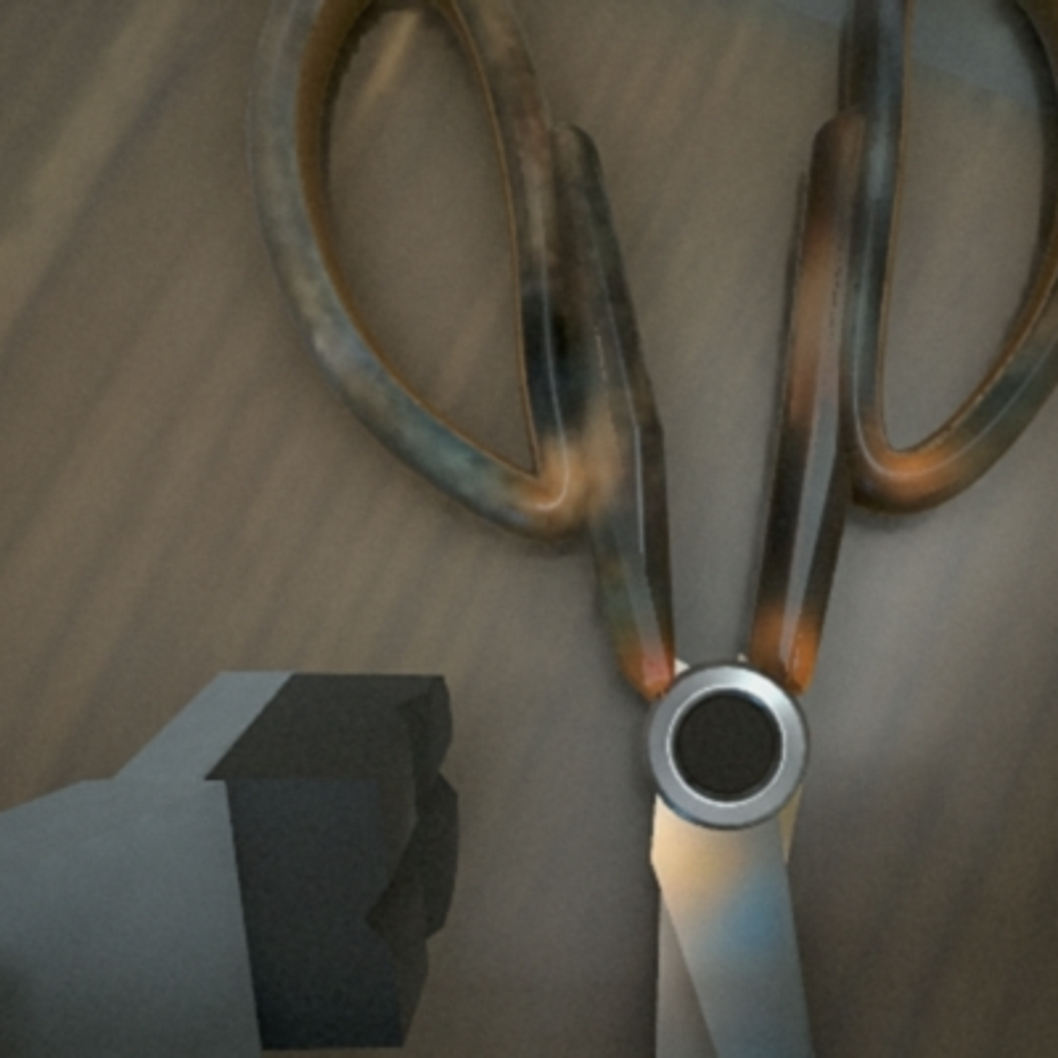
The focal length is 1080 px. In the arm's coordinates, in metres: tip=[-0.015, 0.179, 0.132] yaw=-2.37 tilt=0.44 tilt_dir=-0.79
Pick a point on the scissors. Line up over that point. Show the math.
Scissors: pixel (712, 956)
Spot straight below the gripper: (731, 732)
Error right in the picture ≈ -0.002 m
Error up in the picture ≈ -0.025 m
Picture right, in the arm's axes = (cos(yaw), sin(yaw)) = (cos(-2.37), sin(-2.37)) = (-0.717, -0.697)
Picture up, in the arm's axes = (-sin(yaw), cos(yaw)) = (0.697, -0.717)
Move = error right × picture right + error up × picture up = -0.002 × (-0.717, -0.697) + (-0.025) × (0.697, -0.717) = (-0.016, 0.019) m
New position = tip + move = (-0.015, 0.179) + (-0.016, 0.019) = (-0.031, 0.198) m
Distance to move = √((-0.016)² + 0.019²) = 0.025 m
Lined up already (within 0.02 m)? 0.025 ≥ 0.02, so no
